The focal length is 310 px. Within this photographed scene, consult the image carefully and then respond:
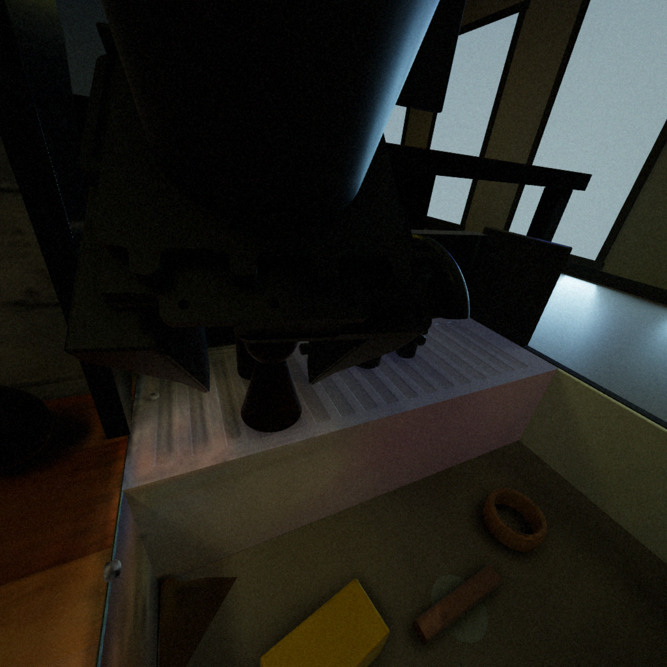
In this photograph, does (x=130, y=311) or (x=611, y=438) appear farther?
(x=611, y=438)

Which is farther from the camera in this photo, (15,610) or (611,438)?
(611,438)

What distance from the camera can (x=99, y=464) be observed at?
0.513 feet

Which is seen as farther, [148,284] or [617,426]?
[617,426]

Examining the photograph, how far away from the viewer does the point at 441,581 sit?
8.03 inches

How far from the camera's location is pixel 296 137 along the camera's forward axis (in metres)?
0.053

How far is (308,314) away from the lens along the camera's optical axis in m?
0.076

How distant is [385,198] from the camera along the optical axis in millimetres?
88

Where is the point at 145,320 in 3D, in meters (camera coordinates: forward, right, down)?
(0.083, -0.051, -0.004)

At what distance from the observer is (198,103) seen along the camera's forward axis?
1.92 inches

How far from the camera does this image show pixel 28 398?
14.6 cm

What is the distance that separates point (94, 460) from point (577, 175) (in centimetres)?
85.5

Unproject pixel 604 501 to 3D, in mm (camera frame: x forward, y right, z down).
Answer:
(259, 229, 142)

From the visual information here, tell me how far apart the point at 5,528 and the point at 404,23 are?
0.688 feet

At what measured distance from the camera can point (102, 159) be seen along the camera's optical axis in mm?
70

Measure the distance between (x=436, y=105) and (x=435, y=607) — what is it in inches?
43.29

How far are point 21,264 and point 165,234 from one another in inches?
5.88
